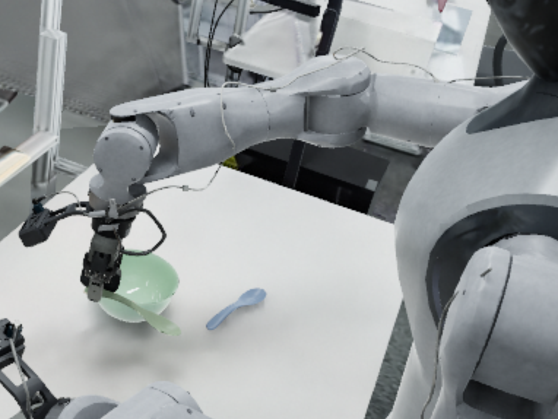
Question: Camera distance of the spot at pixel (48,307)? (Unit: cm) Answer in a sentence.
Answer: The image puts the spot at pixel (48,307) at a depth of 137.7 cm.

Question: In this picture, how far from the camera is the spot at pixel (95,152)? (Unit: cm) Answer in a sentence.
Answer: The camera sees the spot at pixel (95,152) at a depth of 107.3 cm.

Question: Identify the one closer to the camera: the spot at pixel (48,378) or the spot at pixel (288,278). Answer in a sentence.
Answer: The nearer to the camera, of the spot at pixel (48,378) and the spot at pixel (288,278), is the spot at pixel (48,378).

